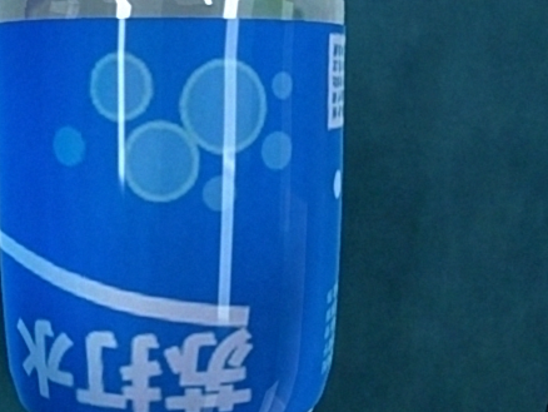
How far is the spot at pixel (424, 115) from me, looking through this camera, in mm?
By my estimate, the spot at pixel (424, 115) is 214mm from the camera.
Measure the spot at pixel (239, 178) to the spot at pixel (516, 253), straight line. [mm]
The real-world distance between the spot at pixel (239, 178) and the spot at pixel (516, 253) is approximately 141mm.
Find the distance between the spot at pixel (390, 382) and the spot at pixel (424, 115). [mm]
The spot at pixel (424, 115) lies at a distance from the spot at pixel (390, 382) of about 74mm.
distance from camera to the spot at pixel (438, 324), in mm?
Measured from the camera, the spot at pixel (438, 324) is 227mm away.
How far back from the lens is the spot at pixel (405, 123), in mm?
In this image, the depth of the spot at pixel (405, 123) is roughly 211mm.
How far back from the lens is the spot at pixel (516, 253), in mm?
The spot at pixel (516, 253) lies at roughly 237mm from the camera.
Estimate the distance that separates the spot at pixel (405, 123) and the spot at pixel (88, 348). [mm]
The estimated distance from the spot at pixel (88, 348) to the spot at pixel (405, 123) is 118mm.
distance camera the spot at pixel (390, 382)
[mm]
The picture puts the spot at pixel (390, 382) at a depth of 223mm.
